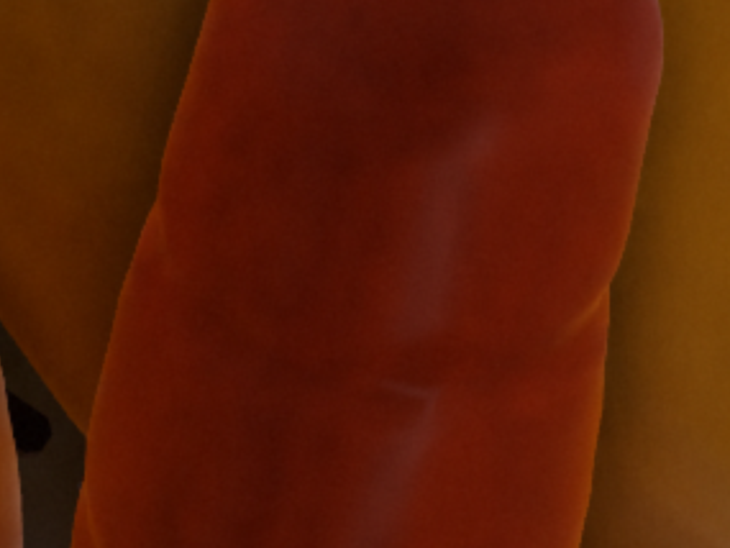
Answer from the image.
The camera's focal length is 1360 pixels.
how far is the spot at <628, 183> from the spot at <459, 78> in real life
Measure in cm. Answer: 0.6
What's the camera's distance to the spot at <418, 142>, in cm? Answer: 2.7
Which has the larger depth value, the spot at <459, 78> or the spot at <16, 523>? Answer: spot at <16, 523>
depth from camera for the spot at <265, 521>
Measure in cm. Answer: 3.2
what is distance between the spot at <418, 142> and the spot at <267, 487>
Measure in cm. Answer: 1.0
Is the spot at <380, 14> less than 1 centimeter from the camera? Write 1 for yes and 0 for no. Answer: 0
